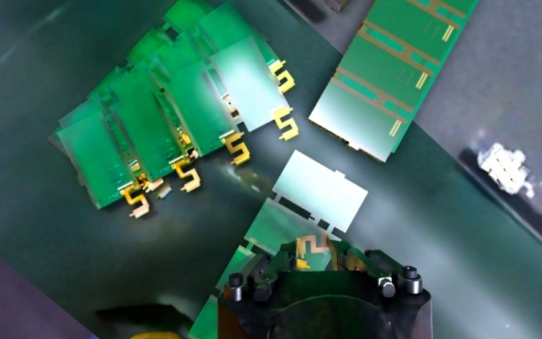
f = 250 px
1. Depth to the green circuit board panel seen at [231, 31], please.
Roughly 23.8 cm.
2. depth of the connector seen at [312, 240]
Looks like 21.8 cm.
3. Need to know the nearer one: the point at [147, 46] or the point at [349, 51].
The nearer one is the point at [349, 51].
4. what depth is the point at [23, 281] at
110.9 cm from the camera.
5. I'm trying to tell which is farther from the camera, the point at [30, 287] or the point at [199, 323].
The point at [30, 287], it's more distant.
